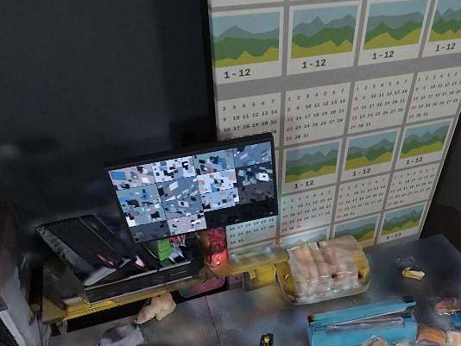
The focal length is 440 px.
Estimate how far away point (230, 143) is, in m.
1.253
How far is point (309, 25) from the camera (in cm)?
130.1
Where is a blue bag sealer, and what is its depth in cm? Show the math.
Pixel: (343, 331)
Edge pixels: (306, 330), (415, 317)
Apparent span = sqrt((415 - 306)^2 + (330 - 317)^2) = 110 px
Actual span ≈ 43.1 cm
Distance from the camera = focal length * actual span / apparent span = 440 * 43.1 / 110 = 172.4 cm
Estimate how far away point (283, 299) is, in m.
1.878
